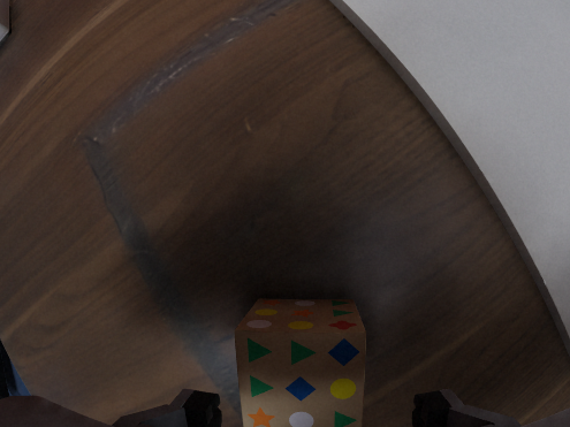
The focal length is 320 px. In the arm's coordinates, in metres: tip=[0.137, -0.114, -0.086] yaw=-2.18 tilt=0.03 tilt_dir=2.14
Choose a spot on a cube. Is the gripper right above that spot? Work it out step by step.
Cube: pixel (326, 371)
Going straight down, the gripper lands at: (317, 400)
Offset right in the picture ≈ 0.004 m
Offset up in the picture ≈ 0.016 m
Picture right, in the arm's axes = (cos(yaw), sin(yaw)) = (cos(-2.18), sin(-2.18)) = (-0.572, -0.820)
Picture up, in the arm's axes = (-sin(yaw), cos(yaw)) = (0.820, -0.572)
Move = offset right × picture right + offset up × picture up = 0.004 × (-0.572, -0.820) + 0.016 × (0.820, -0.572) = (0.011, -0.012) m
New position = tip + move = (0.137, -0.114) + (0.011, -0.012) = (0.148, -0.126) m
Length of the move = √(0.011² + (-0.012)²) = 0.016 m
Lined up (within 0.02 m)? 0.016 < 0.02, so yes
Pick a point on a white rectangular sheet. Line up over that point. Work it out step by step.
White rectangular sheet: pixel (545, 4)
Going straight down, the gripper lands at: (317, 400)
Offset right in the picture ≈ 0.178 m
Offset up in the picture ≈ 0.240 m
Picture right, in the arm's axes = (cos(yaw), sin(yaw)) = (cos(-2.18), sin(-2.18)) = (-0.572, -0.820)
Picture up, in the arm's axes = (-sin(yaw), cos(yaw)) = (0.820, -0.572)
Move = offset right × picture right + offset up × picture up = 0.178 × (-0.572, -0.820) + 0.240 × (0.820, -0.572) = (0.095, -0.283) m
New position = tip + move = (0.137, -0.114) + (0.095, -0.283) = (0.232, -0.397) m
Length of the move = √(0.095² + (-0.283)²) = 0.299 m
Lined up already (within 0.02 m)? 0.299 ≥ 0.02, so no
